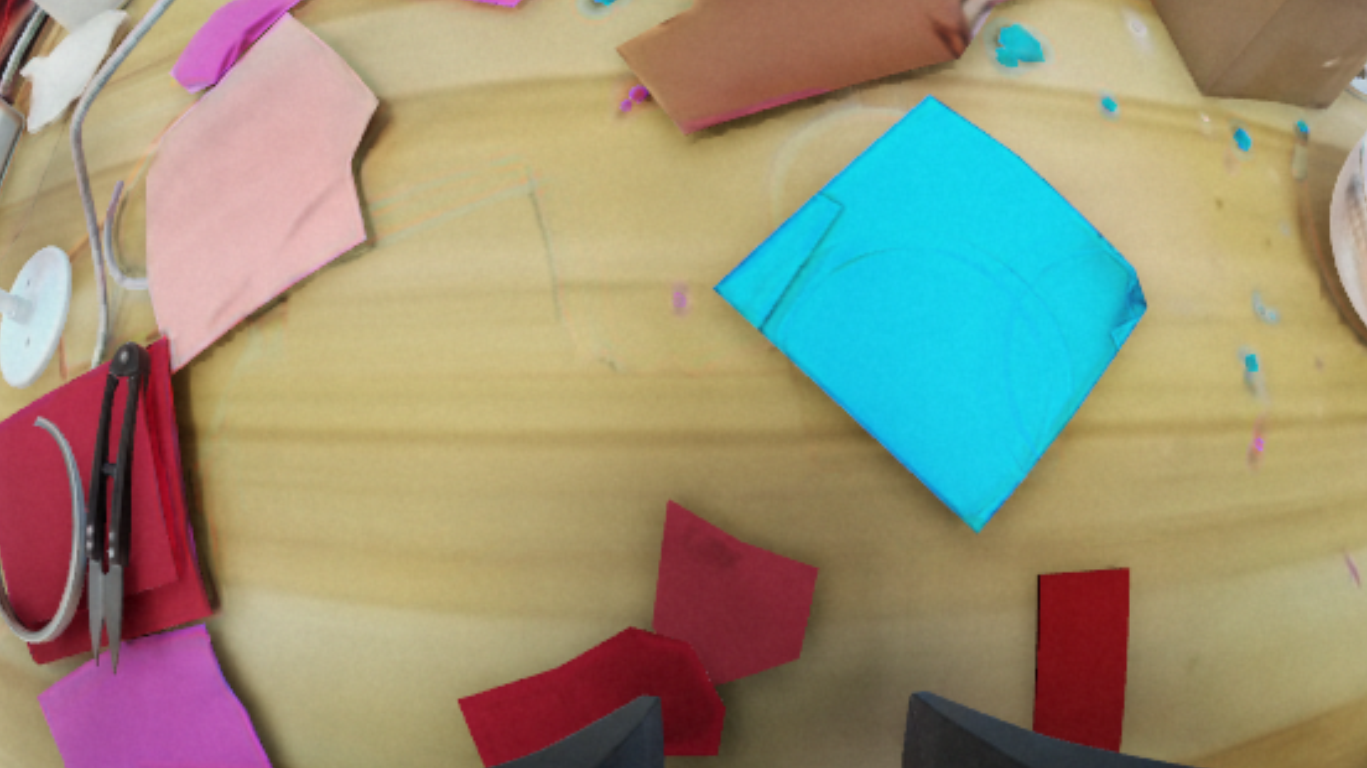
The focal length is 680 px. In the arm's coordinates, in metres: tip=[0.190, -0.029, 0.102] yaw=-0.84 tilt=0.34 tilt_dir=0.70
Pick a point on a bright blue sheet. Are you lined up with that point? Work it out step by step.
Bright blue sheet: at (996, 318)
Where the gripper would land: (768, 660)
Gap right in the picture ≈ 0.061 m
Gap up in the picture ≈ 0.086 m
Picture right, in the arm's axes = (cos(yaw), sin(yaw)) = (cos(-0.84), sin(-0.84)) = (0.667, -0.745)
Picture up, in the arm's axes = (-sin(yaw), cos(yaw)) = (0.745, 0.667)
Move = gap right × picture right + gap up × picture up = 0.061 × (0.667, -0.745) + 0.086 × (0.745, 0.667) = (0.105, 0.012) m
New position = tip + move = (0.190, -0.029) + (0.105, 0.012) = (0.295, -0.017) m
Length of the move = √(0.105² + 0.012²) = 0.106 m
Lined up (within 0.02 m)? 0.106 ≥ 0.02, so no
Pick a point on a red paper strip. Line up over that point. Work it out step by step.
Red paper strip: at (1093, 709)
Where the gripper would land: (768, 660)
Gap right in the picture ≈ 0.087 m
Gap up in the picture ≈ -0.020 m
Picture right, in the arm's axes = (cos(yaw), sin(yaw)) = (cos(-0.84), sin(-0.84)) = (0.667, -0.745)
Picture up, in the arm's axes = (-sin(yaw), cos(yaw)) = (0.745, 0.667)
Move = gap right × picture right + gap up × picture up = 0.087 × (0.667, -0.745) + (-0.020) × (0.745, 0.667) = (0.043, -0.078) m
New position = tip + move = (0.190, -0.029) + (0.043, -0.078) = (0.233, -0.107) m
Length of the move = √(0.043² + (-0.078)²) = 0.089 m
Lined up to begin with (within 0.02 m)? 0.089 ≥ 0.02, so no
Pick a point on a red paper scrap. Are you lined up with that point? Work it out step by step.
Red paper scrap: at (709, 568)
Where the gripper would land: (768, 660)
Gap right in the picture ≈ -0.013 m
Gap up in the picture ≈ 0.023 m
Picture right, in the arm's axes = (cos(yaw), sin(yaw)) = (cos(-0.84), sin(-0.84)) = (0.667, -0.745)
Picture up, in the arm's axes = (-sin(yaw), cos(yaw)) = (0.745, 0.667)
Move = gap right × picture right + gap up × picture up = -0.013 × (0.667, -0.745) + 0.023 × (0.745, 0.667) = (0.008, 0.025) m
New position = tip + move = (0.190, -0.029) + (0.008, 0.025) = (0.198, -0.004) m
Length of the move = √(0.008² + 0.025²) = 0.026 m
Lined up (within 0.02 m)? 0.026 ≥ 0.02, so no
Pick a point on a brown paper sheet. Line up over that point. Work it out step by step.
Brown paper sheet: at (813, 8)
Where the gripper would land: (768, 660)
Gap right in the picture ≈ 0.016 m
Gap up in the picture ≈ 0.190 m
Picture right, in the arm's axes = (cos(yaw), sin(yaw)) = (cos(-0.84), sin(-0.84)) = (0.667, -0.745)
Picture up, in the arm's axes = (-sin(yaw), cos(yaw)) = (0.745, 0.667)
Move = gap right × picture right + gap up × picture up = 0.016 × (0.667, -0.745) + 0.190 × (0.745, 0.667) = (0.152, 0.115) m
New position = tip + move = (0.190, -0.029) + (0.152, 0.115) = (0.342, 0.086) m
Length of the move = √(0.152² + 0.115²) = 0.191 m
Lined up to begin with (within 0.02 m)? 0.191 ≥ 0.02, so no
